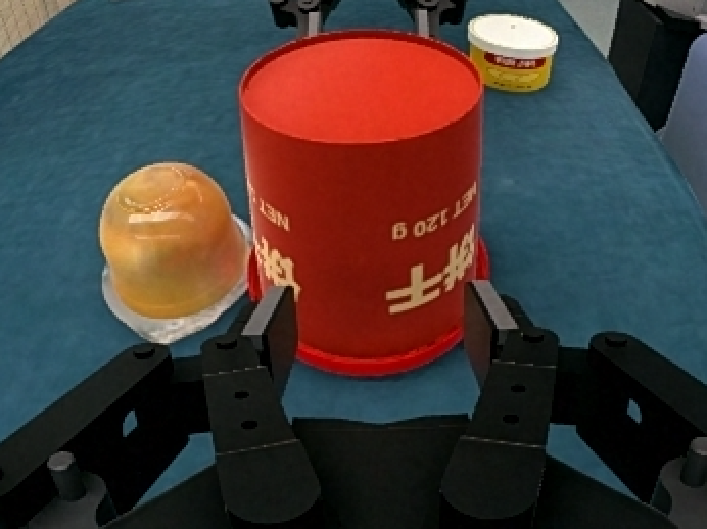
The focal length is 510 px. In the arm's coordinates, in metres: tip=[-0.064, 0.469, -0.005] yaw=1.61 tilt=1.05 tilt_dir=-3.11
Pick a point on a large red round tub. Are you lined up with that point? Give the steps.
Large red round tub: pixel (393, 278)
Where the gripper would land if lowered straight down: (381, 419)
Gap right in the picture ≈ 0.005 m
Gap up in the picture ≈ 0.031 m
Picture right, in the arm's axes = (cos(yaw), sin(yaw)) = (cos(1.61), sin(1.61)) = (-0.039, 0.999)
Picture up, in the arm's axes = (-sin(yaw), cos(yaw)) = (-0.999, -0.039)
Move = gap right · picture right + gap up · picture up = 0.005 · (-0.039, 0.999) + 0.031 · (-0.999, -0.039) = (-0.031, 0.004) m
Goal = tip + move = (-0.064, 0.469) + (-0.031, 0.004) = (-0.095, 0.473) m
Distance to move = √((-0.031)² + 0.004²) = 0.031 m
Lined up (within 0.02 m)? 0.031 ≥ 0.02, so no
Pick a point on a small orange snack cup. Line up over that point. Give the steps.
Small orange snack cup: pixel (166, 242)
Where the gripper would land if lowered straight down: (381, 419)
Gap right in the picture ≈ -0.095 m
Gap up in the picture ≈ 0.062 m
Picture right, in the arm's axes = (cos(yaw), sin(yaw)) = (cos(1.61), sin(1.61)) = (-0.039, 0.999)
Picture up, in the arm's axes = (-sin(yaw), cos(yaw)) = (-0.999, -0.039)
Move = gap right · picture right + gap up · picture up = -0.095 · (-0.039, 0.999) + 0.062 · (-0.999, -0.039) = (-0.058, -0.097) m
Goal = tip + move = (-0.064, 0.469) + (-0.058, -0.097) = (-0.122, 0.372) m
Distance to move = √((-0.058)² + (-0.097)²) = 0.113 m
Lined up before the move (within 0.02 m)? 0.113 ≥ 0.02, so no
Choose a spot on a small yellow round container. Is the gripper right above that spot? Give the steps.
Small yellow round container: pixel (499, 68)
Where the gripper would land if lowered straight down: (381, 419)
Gap right in the picture ≈ 0.101 m
Gap up in the picture ≈ 0.272 m
Picture right, in the arm's axes = (cos(yaw), sin(yaw)) = (cos(1.61), sin(1.61)) = (-0.039, 0.999)
Picture up, in the arm's axes = (-sin(yaw), cos(yaw)) = (-0.999, -0.039)
Move = gap right · picture right + gap up · picture up = 0.101 · (-0.039, 0.999) + 0.272 · (-0.999, -0.039) = (-0.276, 0.090) m
Goal = tip + move = (-0.064, 0.469) + (-0.276, 0.090) = (-0.340, 0.559) m
Distance to move = √((-0.276)² + 0.090²) = 0.290 m
Lined up (within 0.02 m)? 0.290 ≥ 0.02, so no
